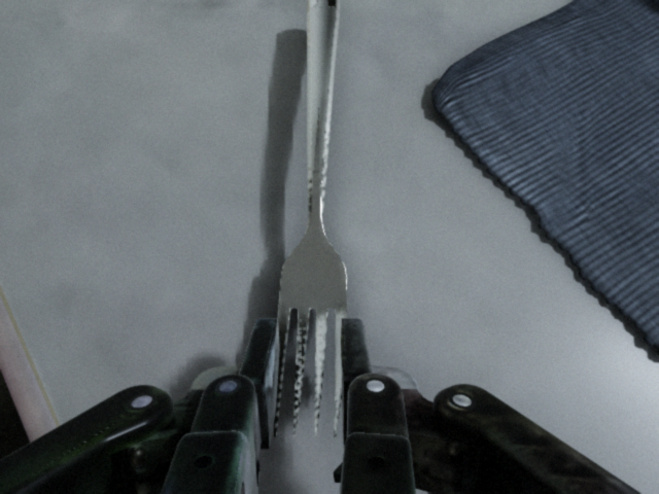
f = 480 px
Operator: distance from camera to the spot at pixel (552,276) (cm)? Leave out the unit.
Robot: 19.0
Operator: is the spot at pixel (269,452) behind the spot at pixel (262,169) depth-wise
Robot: no
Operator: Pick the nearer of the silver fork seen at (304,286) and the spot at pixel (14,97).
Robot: silver fork seen at (304,286)
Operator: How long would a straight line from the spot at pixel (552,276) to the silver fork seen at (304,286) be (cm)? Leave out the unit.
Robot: 9.9
